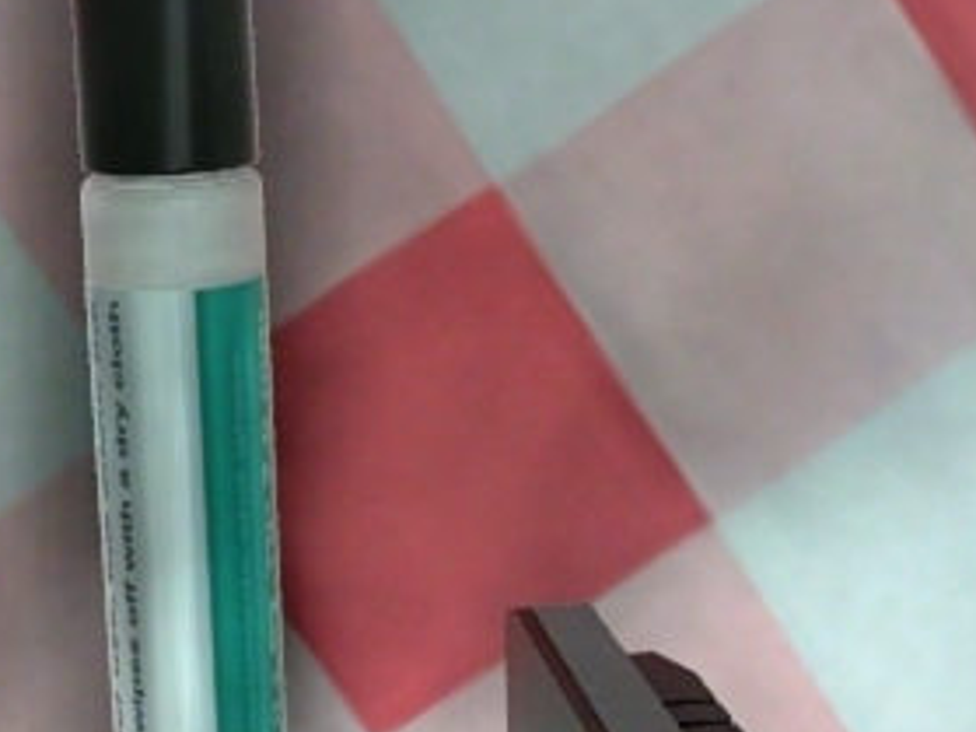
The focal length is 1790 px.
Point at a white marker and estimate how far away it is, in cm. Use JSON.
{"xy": [190, 327], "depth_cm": 15.4}
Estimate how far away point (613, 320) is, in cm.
17.2
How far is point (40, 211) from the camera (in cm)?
16.7
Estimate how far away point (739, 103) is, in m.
0.170
